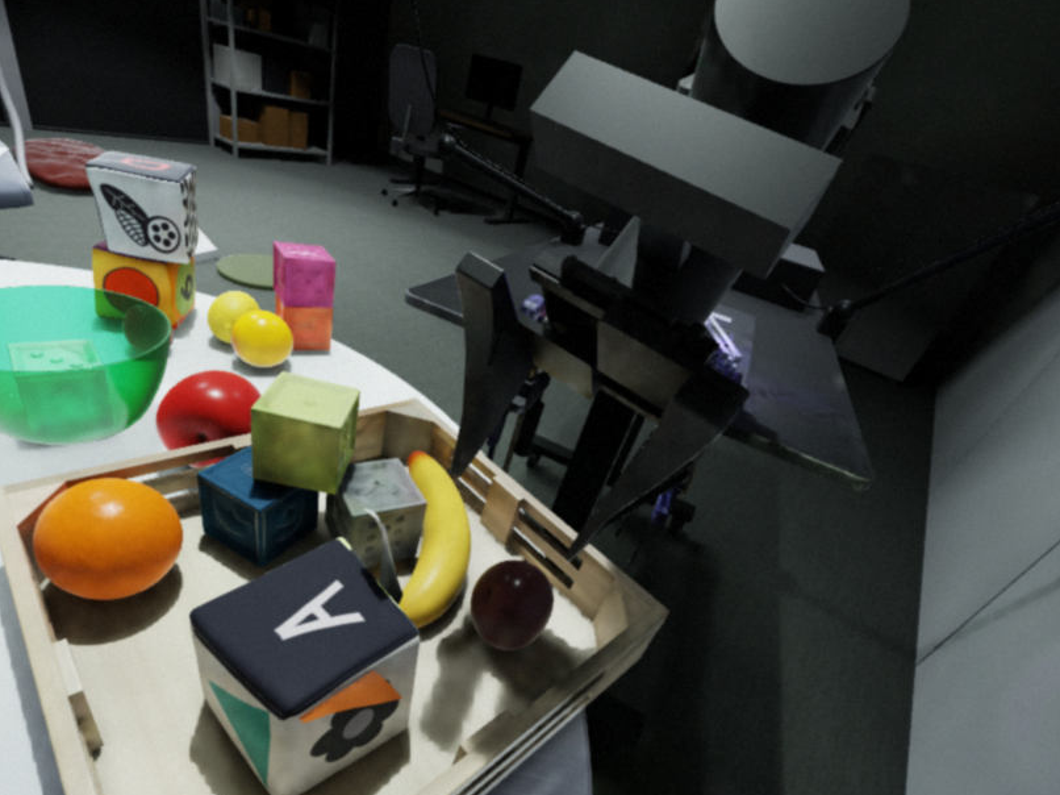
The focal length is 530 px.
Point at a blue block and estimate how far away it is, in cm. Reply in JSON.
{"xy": [272, 516], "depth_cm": 34.8}
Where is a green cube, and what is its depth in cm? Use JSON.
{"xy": [289, 412], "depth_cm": 32.6}
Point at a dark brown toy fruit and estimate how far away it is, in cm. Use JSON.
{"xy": [505, 600], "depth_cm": 31.9}
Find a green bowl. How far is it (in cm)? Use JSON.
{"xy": [61, 313], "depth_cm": 45.4}
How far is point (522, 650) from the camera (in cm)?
35.0
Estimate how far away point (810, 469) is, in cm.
58.3
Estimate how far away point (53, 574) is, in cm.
27.9
